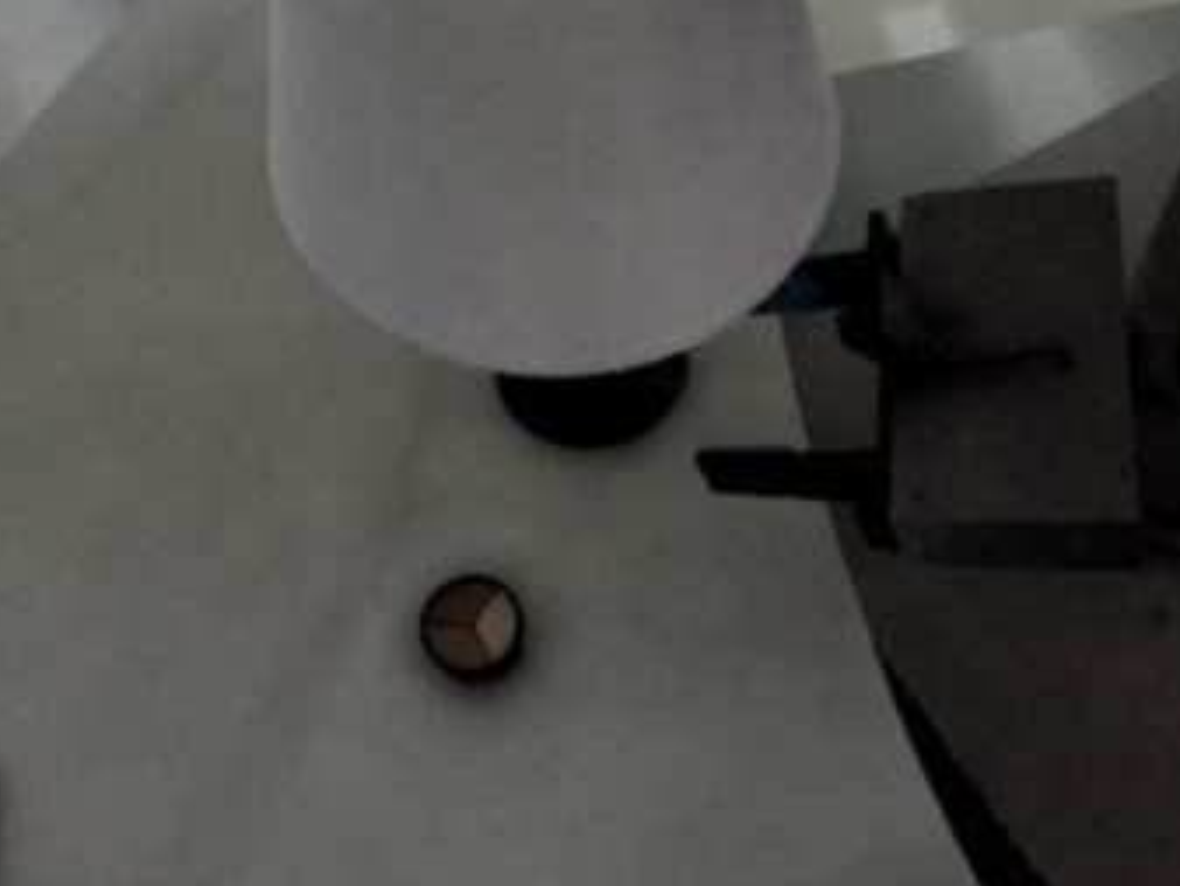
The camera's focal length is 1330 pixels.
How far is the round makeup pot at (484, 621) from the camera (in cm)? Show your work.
True size ≈ 5.2 cm
Edge pixels: (474, 575), (474, 686)
Apparent size = 686 - 575 = 111 px
Distance from the camera = focal length × true size / apparent size = 1330 × 5.2 / 111 = 62.3 cm
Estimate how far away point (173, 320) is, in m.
0.78
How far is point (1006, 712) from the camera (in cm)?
89.4
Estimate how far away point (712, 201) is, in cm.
44.3
